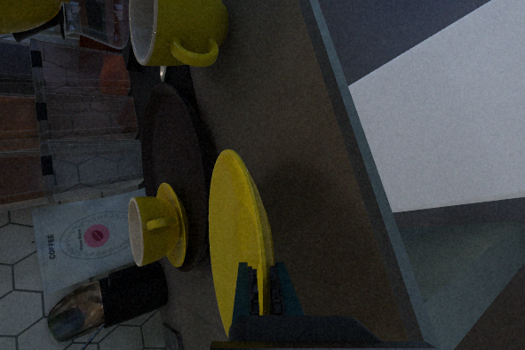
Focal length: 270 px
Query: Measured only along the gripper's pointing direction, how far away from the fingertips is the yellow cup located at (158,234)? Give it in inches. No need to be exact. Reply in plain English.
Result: Measured along the approach axis, the fingertips are short of the yellow cup located at (158,234) by 8 in.
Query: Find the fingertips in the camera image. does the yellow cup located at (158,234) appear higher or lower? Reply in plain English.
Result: The yellow cup located at (158,234) is higher in the camera image.
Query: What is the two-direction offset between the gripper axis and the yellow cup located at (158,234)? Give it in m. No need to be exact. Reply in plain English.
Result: The alignment correction needed for the yellow cup located at (158,234) in the gripper's own frame is 0.12 m to the left and 0.08 m down.
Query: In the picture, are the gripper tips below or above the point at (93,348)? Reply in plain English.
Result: The gripper tips appear above the point at (93,348) in the picture.
